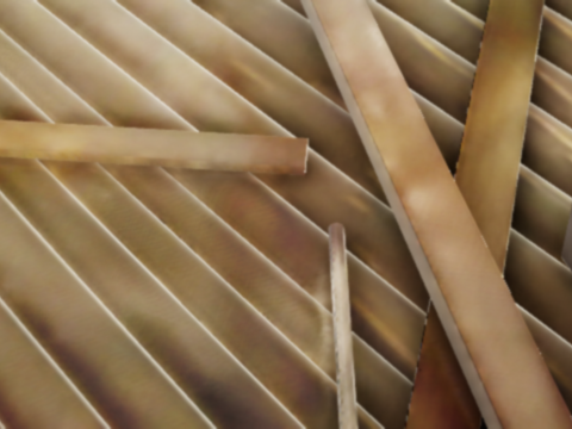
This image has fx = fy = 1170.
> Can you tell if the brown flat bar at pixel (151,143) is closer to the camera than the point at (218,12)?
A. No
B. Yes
B
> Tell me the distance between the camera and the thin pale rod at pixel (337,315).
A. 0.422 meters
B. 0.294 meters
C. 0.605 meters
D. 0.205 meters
B
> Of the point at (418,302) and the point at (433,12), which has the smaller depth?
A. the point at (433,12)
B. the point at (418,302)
B
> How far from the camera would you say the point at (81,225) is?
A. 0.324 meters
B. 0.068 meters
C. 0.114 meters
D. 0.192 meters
A
